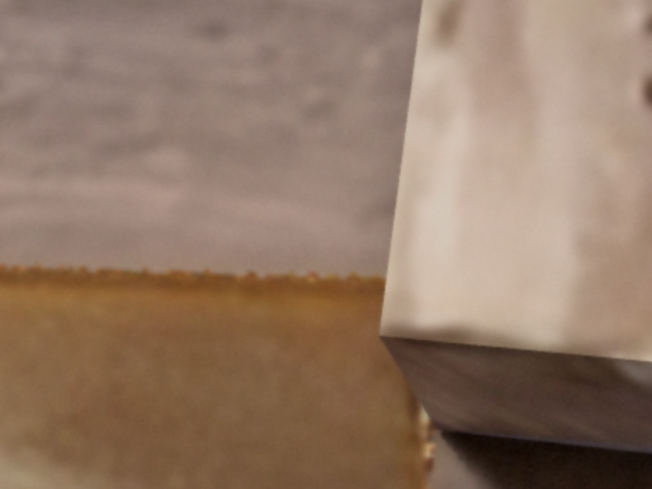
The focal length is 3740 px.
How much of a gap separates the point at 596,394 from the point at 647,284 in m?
0.017

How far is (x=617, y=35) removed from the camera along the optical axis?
521mm

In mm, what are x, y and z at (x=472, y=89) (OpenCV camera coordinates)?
(20, -22, 519)

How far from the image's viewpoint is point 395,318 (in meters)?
0.509

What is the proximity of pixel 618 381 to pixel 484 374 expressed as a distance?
1.9 cm

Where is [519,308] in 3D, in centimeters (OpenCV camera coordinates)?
(2.6, 0.9, 50.9)

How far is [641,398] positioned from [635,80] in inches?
1.75

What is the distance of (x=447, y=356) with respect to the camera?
0.511 m

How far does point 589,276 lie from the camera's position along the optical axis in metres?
0.509

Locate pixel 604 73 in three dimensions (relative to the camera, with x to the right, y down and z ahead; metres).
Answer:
(0.039, -0.024, 0.519)

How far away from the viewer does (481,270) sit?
0.511 meters

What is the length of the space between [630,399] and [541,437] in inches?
1.16

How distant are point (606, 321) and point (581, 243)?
0.012 m

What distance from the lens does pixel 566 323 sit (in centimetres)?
50.7

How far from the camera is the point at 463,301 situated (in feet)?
1.671

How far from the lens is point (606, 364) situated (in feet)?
1.662

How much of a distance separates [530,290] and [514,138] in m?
0.022

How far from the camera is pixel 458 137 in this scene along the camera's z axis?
51.7 centimetres
